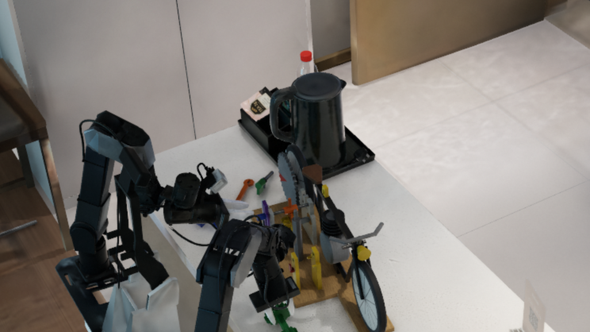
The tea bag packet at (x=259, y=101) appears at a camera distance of 3.31 m.
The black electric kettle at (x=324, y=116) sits 3.05 m from the camera.
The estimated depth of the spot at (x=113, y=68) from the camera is 4.25 m.
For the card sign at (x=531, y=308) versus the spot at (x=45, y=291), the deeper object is the spot at (x=45, y=291).
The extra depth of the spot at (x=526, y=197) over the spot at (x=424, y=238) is 1.43 m.
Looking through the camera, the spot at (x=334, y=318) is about 2.75 m away.
